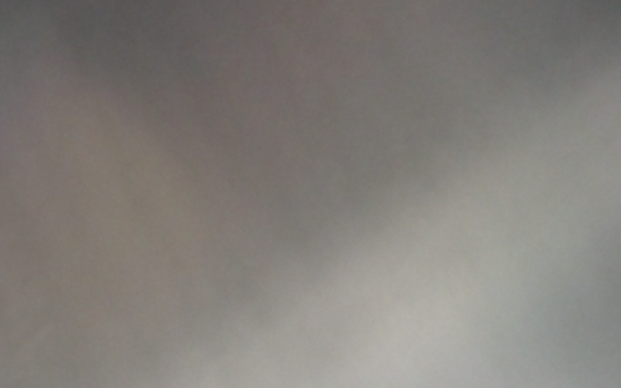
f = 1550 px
Where along the depth axis is point (581, 341), counting from the camera?
approx. 70.3 centimetres

Looking at this photo, is point (452, 298) or point (32, 42) farther from where the picture was taken?
point (32, 42)

How big is the depth gap between point (159, 192) and point (600, 261)?
approx. 10.8 centimetres

Give me the depth of point (547, 275).
approx. 71.0 centimetres

Distance of point (352, 88) from camera < 180 centimetres?
yep

Find the distance between point (547, 275) and point (600, 261).
approx. 2.6 centimetres

